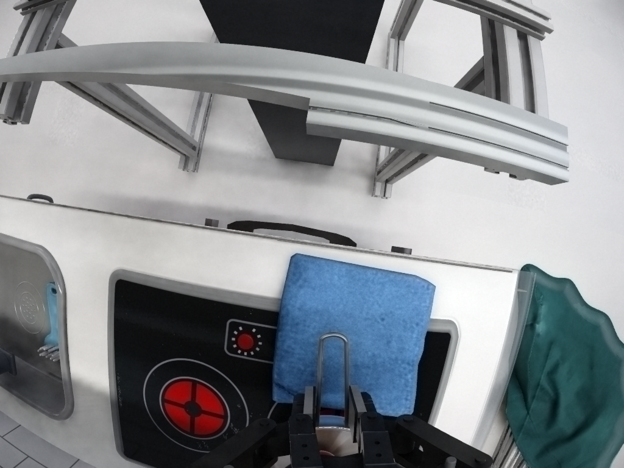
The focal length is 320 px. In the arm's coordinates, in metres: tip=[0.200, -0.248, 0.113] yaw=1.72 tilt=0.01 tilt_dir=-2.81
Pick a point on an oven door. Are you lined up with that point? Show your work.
Oven door: at (246, 226)
Where the gripper would land: (329, 383)
Offset right in the picture ≈ -0.095 m
Offset up in the picture ≈ 0.119 m
Picture right, in the arm's axes = (cos(yaw), sin(yaw)) = (cos(1.72), sin(1.72)) = (-0.149, 0.989)
Picture up, in the arm's axes = (-sin(yaw), cos(yaw)) = (-0.989, -0.149)
Move = offset right * picture right + offset up * picture up = -0.095 * (-0.149, 0.989) + 0.119 * (-0.989, -0.149) = (-0.104, -0.112) m
Target = tip + move = (0.200, -0.248) + (-0.104, -0.112) = (0.096, -0.360) m
Distance to move = sqrt((-0.104)^2 + (-0.112)^2) = 0.153 m
Lined up (within 0.02 m)? 0.153 >= 0.02, so no
